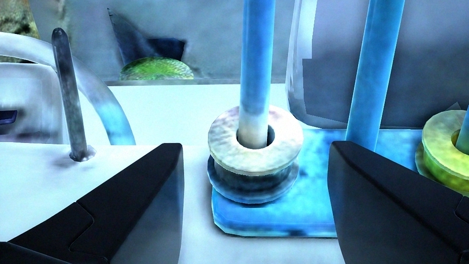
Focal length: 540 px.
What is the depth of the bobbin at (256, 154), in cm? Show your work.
Real size ≈ 2.0 cm
Edge pixels: (210, 154), (299, 154)
Apparent size = 299 - 210 = 89 px
Depth = focal length × real size / apparent size = 540 × 2.0 / 89 = 12.1 cm
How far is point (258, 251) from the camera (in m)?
0.124
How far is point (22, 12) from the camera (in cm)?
56.4
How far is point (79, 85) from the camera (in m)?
0.188
